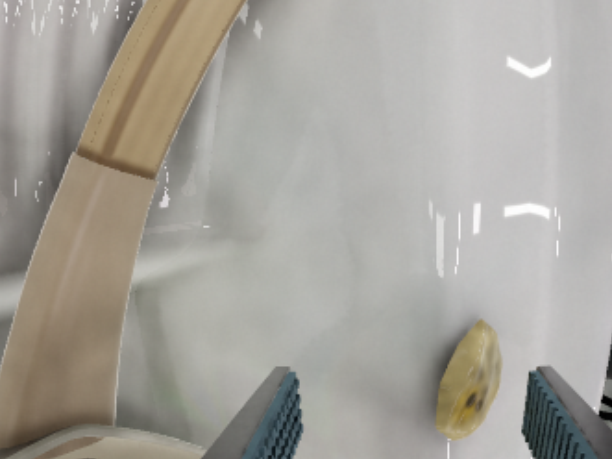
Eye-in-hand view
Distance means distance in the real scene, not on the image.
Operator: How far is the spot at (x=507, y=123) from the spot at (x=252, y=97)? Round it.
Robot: It comes to 9 centimetres.
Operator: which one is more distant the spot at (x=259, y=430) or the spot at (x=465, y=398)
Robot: The spot at (x=465, y=398) is the more distant one.
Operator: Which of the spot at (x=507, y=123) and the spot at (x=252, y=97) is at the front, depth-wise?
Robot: The nearer one is the spot at (x=507, y=123).
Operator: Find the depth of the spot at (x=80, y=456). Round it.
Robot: It's 17 centimetres away.
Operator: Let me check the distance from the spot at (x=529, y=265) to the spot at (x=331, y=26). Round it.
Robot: ~11 centimetres
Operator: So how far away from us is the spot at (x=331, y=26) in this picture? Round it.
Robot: 14 centimetres, roughly.
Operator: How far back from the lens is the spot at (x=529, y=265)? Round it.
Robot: It's 15 centimetres away.
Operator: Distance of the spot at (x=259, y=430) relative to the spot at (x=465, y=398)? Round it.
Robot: Somewhere around 7 centimetres.
